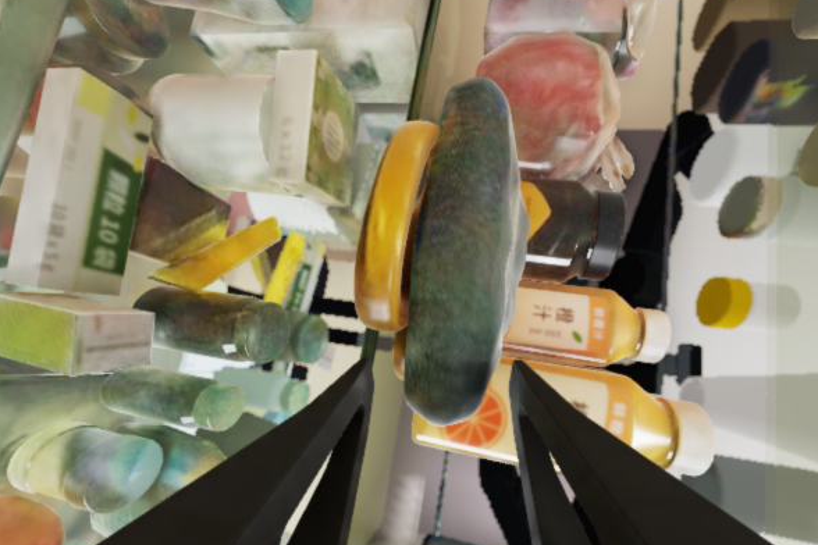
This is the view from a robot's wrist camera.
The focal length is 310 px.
Which is nearer the gripper, the dark rounded slab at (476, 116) or the small carton at (6, 320)?
dark rounded slab

How far am I from the long white medicine carton at (91, 157), measured at the fingertips? (in cm) Just the number.
28.5

lateral offset of the point at (579, 249) from the gripper fingers? (in cm) Just the number. Use signs: + is right.
9.6

